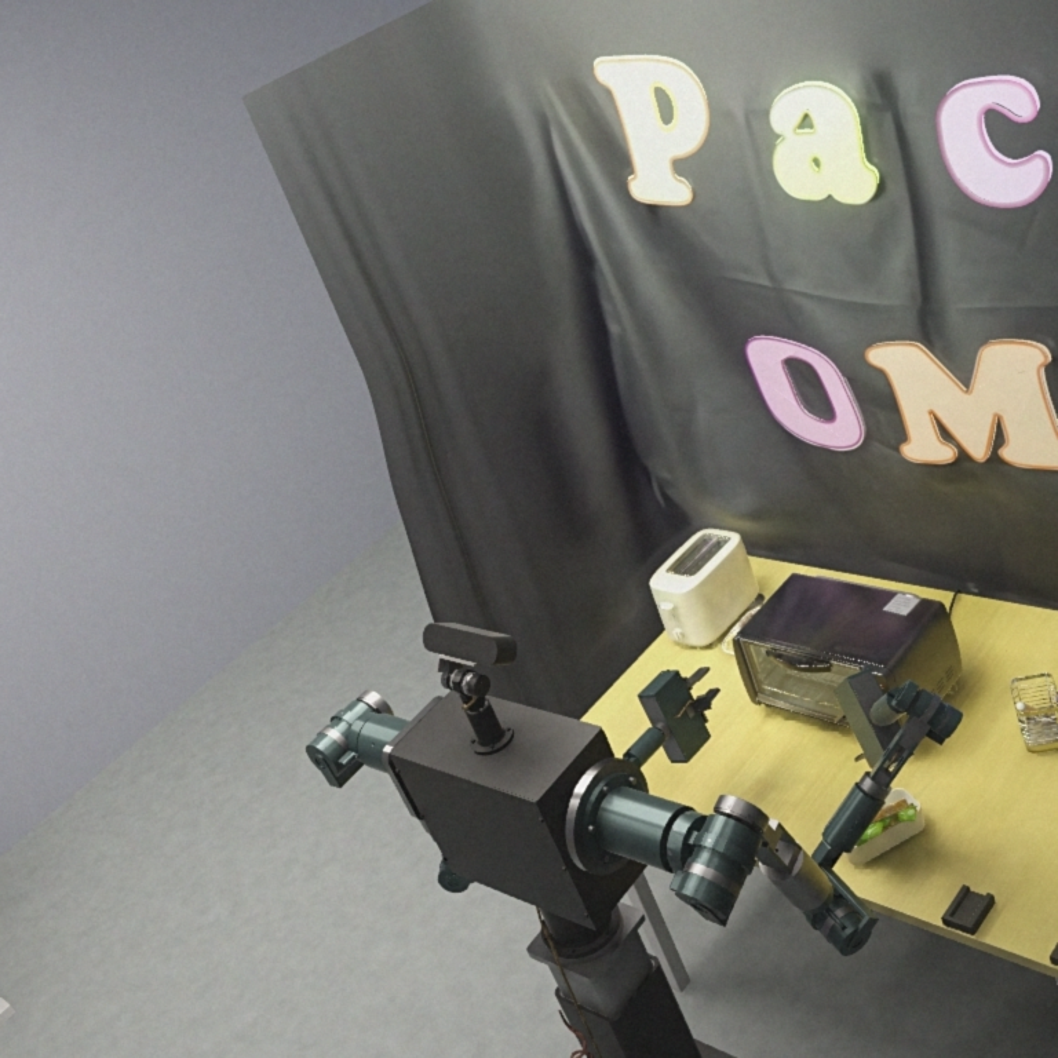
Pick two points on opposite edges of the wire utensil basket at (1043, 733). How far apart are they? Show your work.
True span ≈ 13.7 cm
Edges: (1031, 675), (1046, 750)
Apparent span = √((1046 − 1031)² + (750 − 675)²) = 76 px
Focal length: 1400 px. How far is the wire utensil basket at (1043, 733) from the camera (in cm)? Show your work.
Depth = focal length × true span ÷ apparent span = 1400 × 13.7 ÷ 76 = 252.4 cm
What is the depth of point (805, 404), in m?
3.026
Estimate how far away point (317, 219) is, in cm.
286.8
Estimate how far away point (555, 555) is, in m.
3.350
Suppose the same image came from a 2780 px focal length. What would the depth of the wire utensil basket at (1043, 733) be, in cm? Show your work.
Depth = focal length × true span ÷ apparent span = 2780 × 13.7 ÷ 76 = 501.1 cm
